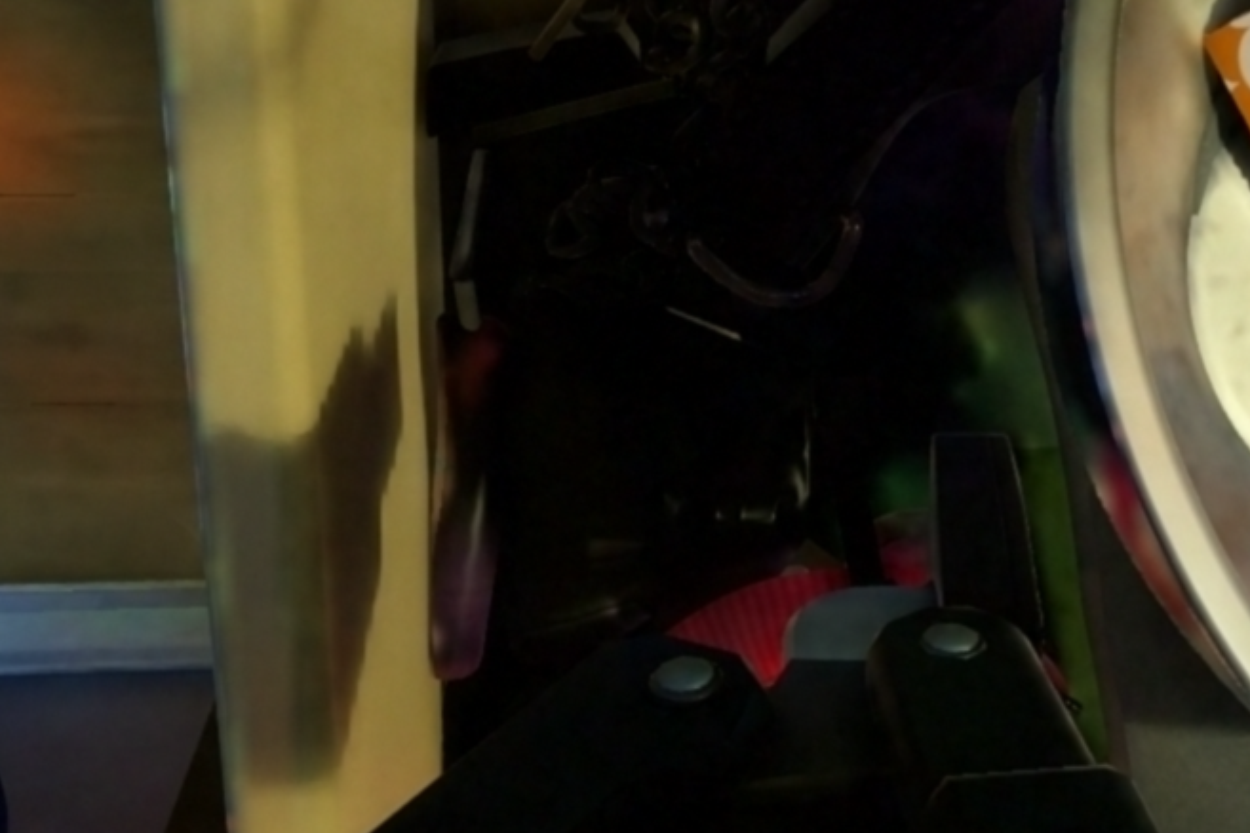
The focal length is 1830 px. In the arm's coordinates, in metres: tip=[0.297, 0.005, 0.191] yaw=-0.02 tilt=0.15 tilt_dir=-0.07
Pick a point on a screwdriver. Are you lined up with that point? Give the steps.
Screwdriver: pixel (478, 523)
Where the gripper would land: (891, 111)
Gap right in the picture ≈ -0.076 m
Gap up in the picture ≈ -0.066 m
Picture right, in the arm's axes = (cos(yaw), sin(yaw)) = (cos(-0.02), sin(-0.02)) = (1.000, -0.020)
Picture up, in the arm's axes = (-sin(yaw), cos(yaw)) = (0.020, 1.000)
Move = gap right * picture right + gap up * picture up = -0.076 * (1.000, -0.020) + (-0.066) * (0.020, 1.000) = (-0.077, -0.064) m
Target = tip + move = (0.297, 0.005) + (-0.077, -0.064) = (0.220, -0.059) m
Distance to move = sqrt((-0.077)^2 + (-0.064)^2) = 0.100 m
Lined up (within 0.02 m)? 0.100 >= 0.02, so no
